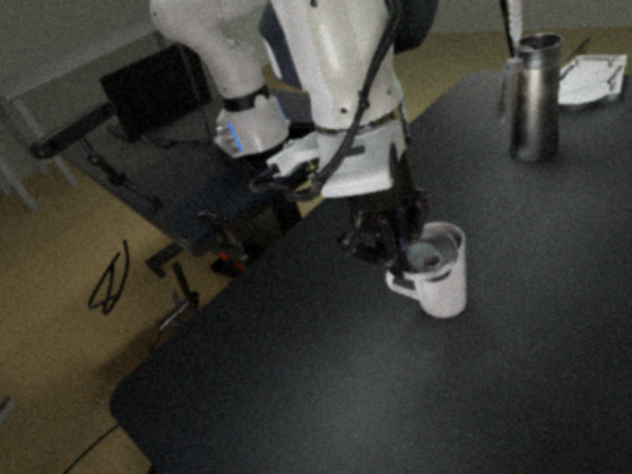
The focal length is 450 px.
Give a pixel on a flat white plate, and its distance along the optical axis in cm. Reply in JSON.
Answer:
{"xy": [587, 77], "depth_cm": 110.2}

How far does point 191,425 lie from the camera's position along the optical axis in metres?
0.663

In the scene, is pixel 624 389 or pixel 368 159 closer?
pixel 368 159

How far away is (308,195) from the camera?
393 millimetres

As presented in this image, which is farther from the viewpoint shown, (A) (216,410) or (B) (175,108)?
(B) (175,108)

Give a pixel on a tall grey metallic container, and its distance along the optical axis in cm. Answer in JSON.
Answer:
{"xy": [531, 77], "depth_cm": 82.6}

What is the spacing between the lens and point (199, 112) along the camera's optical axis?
1616mm

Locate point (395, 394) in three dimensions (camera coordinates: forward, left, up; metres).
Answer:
(0.616, -0.109, -0.215)

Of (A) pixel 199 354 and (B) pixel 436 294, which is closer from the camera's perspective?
(B) pixel 436 294

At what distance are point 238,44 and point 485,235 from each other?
66.4 centimetres

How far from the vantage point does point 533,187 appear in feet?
2.855

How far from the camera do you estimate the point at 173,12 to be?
897 mm

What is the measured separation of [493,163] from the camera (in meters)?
0.965

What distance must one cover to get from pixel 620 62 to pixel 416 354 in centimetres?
97.6

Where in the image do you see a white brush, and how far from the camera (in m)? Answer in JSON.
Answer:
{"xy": [516, 15], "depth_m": 0.794}

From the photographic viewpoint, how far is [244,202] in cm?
101.2

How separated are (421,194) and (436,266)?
3.64 inches

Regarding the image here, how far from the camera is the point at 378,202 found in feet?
1.494

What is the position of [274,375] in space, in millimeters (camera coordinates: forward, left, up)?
(692, 63, -212)

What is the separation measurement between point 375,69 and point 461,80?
1.096m
